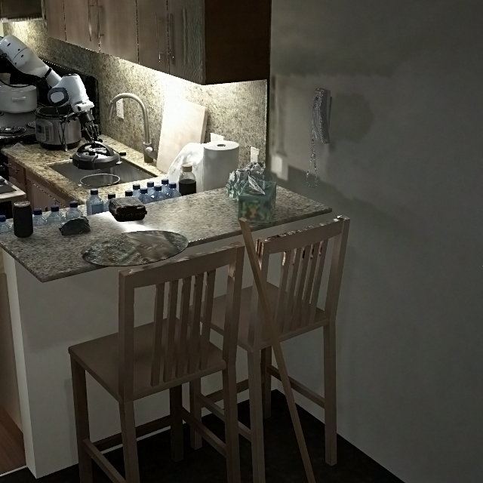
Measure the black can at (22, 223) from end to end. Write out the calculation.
Physical size: about 13.2 cm
Endpoints: (21, 200), (23, 237)
Apparent size = sqrt((23 - 21)^2 + (237 - 200)^2) = 37 px
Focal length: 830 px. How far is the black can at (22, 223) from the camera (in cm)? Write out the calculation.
Distance from the camera = focal length * physical size / apparent size = 830 * 13.2 / 37 = 296.1 cm
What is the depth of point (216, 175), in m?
3.537
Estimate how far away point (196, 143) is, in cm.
389.4
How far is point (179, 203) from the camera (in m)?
3.323
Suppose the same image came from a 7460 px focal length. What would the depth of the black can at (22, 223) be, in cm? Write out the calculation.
Distance from the camera = focal length * physical size / apparent size = 7460 * 13.2 / 37 = 2661.4 cm
